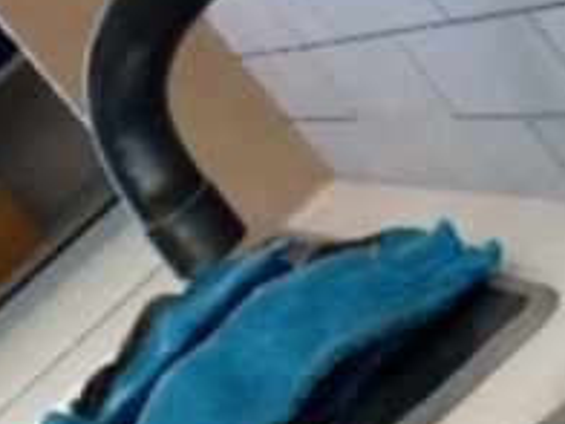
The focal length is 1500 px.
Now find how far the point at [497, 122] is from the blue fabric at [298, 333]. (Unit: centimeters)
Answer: Roughly 10 cm
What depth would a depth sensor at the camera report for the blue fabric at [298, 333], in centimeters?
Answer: Roughly 47 cm
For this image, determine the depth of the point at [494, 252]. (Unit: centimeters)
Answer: Roughly 47 cm
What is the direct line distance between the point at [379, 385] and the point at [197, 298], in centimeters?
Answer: Roughly 9 cm
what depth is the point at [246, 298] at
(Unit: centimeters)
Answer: Roughly 52 cm
